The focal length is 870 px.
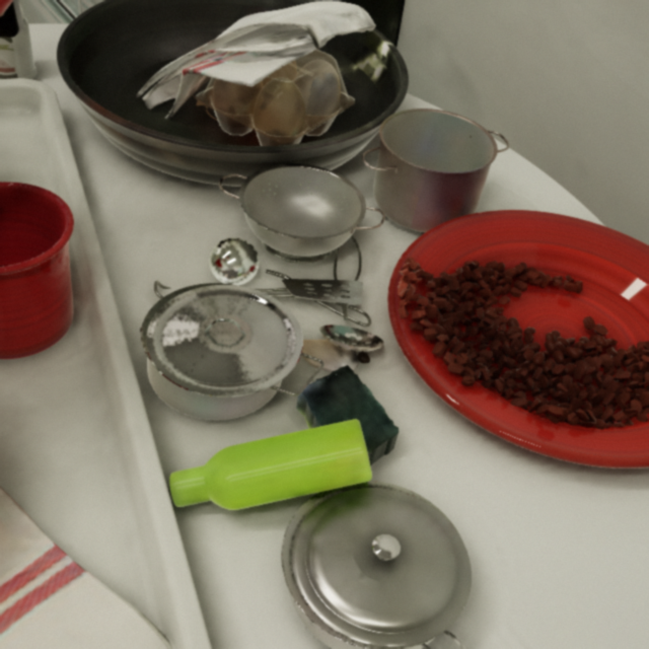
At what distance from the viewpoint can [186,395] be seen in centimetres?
53.6

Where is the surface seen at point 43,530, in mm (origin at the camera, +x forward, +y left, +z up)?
(476, 153, -112)

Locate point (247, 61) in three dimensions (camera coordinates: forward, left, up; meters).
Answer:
(0.736, 0.064, 0.221)

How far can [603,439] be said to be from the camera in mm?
553

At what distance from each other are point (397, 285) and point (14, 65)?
436 mm

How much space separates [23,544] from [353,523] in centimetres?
17.5

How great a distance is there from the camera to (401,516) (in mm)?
476

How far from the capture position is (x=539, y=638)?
0.469 metres

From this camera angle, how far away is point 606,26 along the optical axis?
831 mm

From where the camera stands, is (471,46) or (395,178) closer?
(395,178)

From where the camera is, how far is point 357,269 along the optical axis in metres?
0.679

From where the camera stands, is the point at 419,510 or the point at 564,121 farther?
the point at 564,121

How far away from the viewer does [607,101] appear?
2.813 ft

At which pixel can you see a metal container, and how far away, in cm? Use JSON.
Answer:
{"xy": [419, 161], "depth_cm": 76.8}

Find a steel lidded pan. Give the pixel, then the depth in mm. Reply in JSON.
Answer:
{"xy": [334, 642], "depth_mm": 440}

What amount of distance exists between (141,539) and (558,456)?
25.2cm

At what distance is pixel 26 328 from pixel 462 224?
34.1 centimetres

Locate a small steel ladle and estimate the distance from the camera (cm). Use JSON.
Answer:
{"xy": [232, 267], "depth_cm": 64.0}

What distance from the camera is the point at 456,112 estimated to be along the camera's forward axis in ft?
3.427

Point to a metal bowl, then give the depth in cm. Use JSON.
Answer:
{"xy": [318, 217], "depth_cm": 70.4}

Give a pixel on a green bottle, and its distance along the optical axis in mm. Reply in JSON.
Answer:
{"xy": [313, 456], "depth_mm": 479}

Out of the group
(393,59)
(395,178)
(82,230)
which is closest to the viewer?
(82,230)
